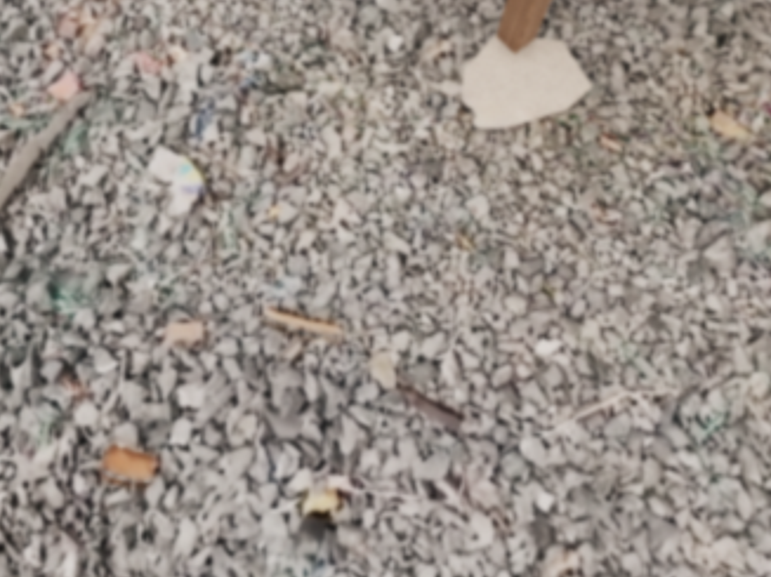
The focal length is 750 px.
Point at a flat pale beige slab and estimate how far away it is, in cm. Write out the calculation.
Pixel: (503, 104)
Endpoints: (462, 93), (573, 58)
Apparent size = √((573 - 462)² + (93 - 58)²) = 116 px
Physical size ≈ 14.4 cm
Distance = focal length · physical size / apparent size = 750 · 14.4 / 116 = 93.1 cm
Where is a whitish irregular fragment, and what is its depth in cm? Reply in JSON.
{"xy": [166, 168], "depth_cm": 88.8}
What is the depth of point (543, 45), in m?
0.909
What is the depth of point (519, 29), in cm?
86.3
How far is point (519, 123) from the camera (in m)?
0.881
